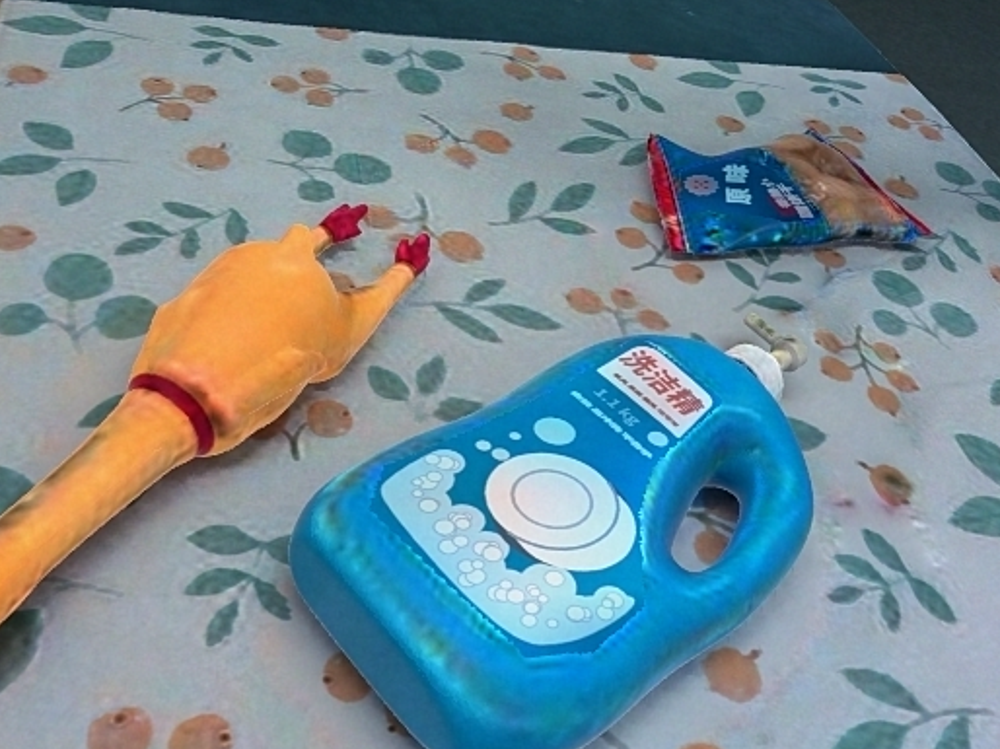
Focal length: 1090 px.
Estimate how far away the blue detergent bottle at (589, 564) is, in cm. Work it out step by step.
Actual span ≈ 12.8 cm
Edges: (472, 414), (673, 671)
Apparent span = sqrt((673 - 472)^2 + (671 - 414)^2) = 326 px
Distance = focal length * actual span / apparent span = 1090 * 12.8 / 326 = 42.8 cm
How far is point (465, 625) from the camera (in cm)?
37.7
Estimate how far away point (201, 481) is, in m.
0.470
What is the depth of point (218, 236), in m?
0.598
